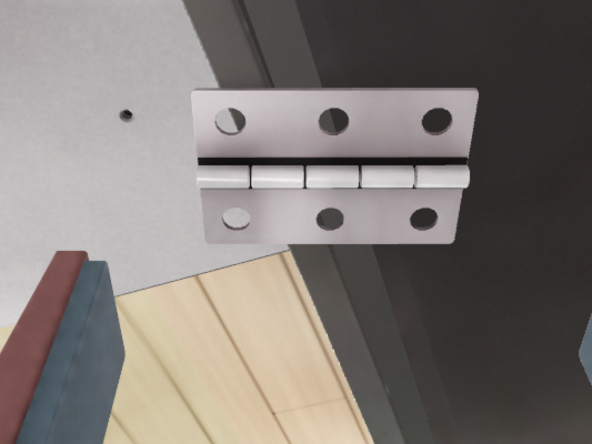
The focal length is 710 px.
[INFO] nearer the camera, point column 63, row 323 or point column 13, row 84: Point column 63, row 323.
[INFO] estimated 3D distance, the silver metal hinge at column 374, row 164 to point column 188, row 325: 1211 mm.
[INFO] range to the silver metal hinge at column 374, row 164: 128 mm.
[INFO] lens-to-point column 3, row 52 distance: 570 mm.
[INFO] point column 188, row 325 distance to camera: 1303 mm.
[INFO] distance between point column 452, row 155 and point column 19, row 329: 79 mm.
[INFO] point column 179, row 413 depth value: 1450 mm.
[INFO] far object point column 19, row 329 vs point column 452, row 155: Point column 452, row 155.
